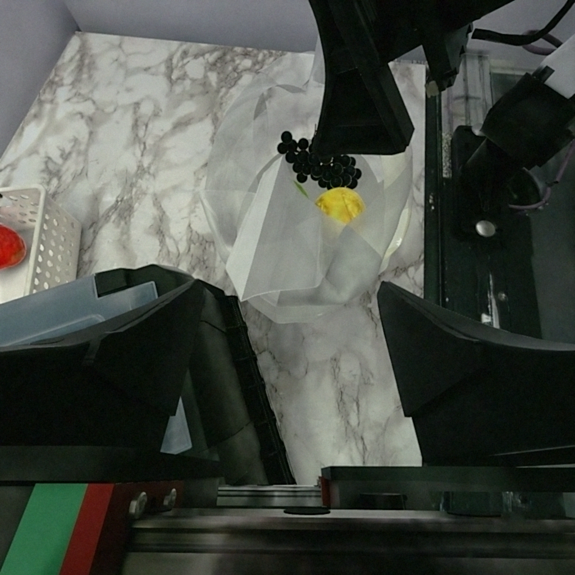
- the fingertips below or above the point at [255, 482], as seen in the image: Above.
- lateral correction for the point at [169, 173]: Left.
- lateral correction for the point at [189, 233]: Left.
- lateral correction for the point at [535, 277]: Right.
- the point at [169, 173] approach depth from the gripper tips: 0.329 m.
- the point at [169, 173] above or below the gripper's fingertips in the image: Above.
